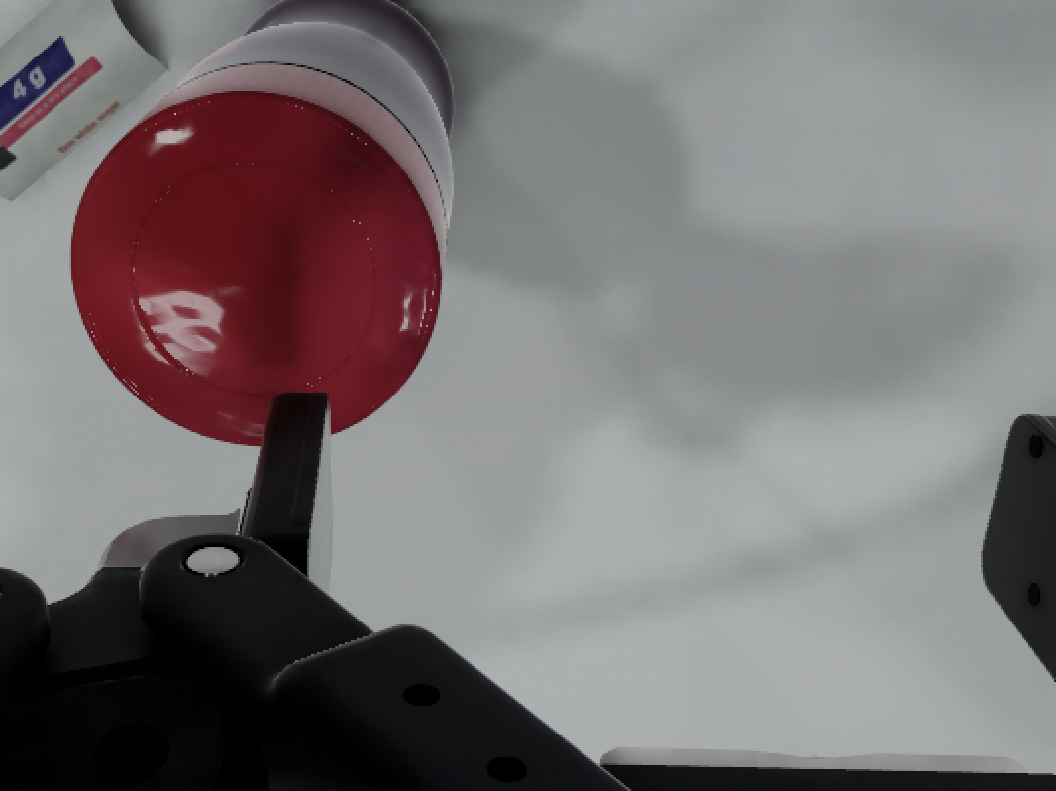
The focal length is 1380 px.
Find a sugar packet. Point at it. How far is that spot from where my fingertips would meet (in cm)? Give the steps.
Where the fingertips would meet: pixel (649, 442), depth ≈ 17.0 cm
Sugar packet: pixel (18, 108), depth ≈ 28.4 cm
Forward = object depth - fingertip depth = 28.4 - 17.0 = 11.4 cm
Right of the fingertips ≈ -11.1 cm
Down from the fingertips ≈ -6.5 cm
Total distance = sqrt(forward^2 + right^2 + down^2) = sqrt(11.4^2 + (-11.1)^2 + (-6.5)^2) = 17.2 cm
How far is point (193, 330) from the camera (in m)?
0.18
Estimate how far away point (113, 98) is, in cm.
29.0
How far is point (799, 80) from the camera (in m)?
0.29
